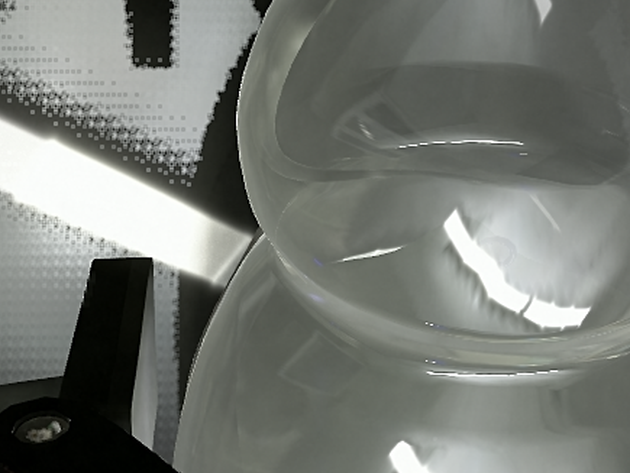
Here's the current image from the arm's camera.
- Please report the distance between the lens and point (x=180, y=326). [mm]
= 212
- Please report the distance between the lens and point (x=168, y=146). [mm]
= 187
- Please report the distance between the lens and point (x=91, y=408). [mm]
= 118
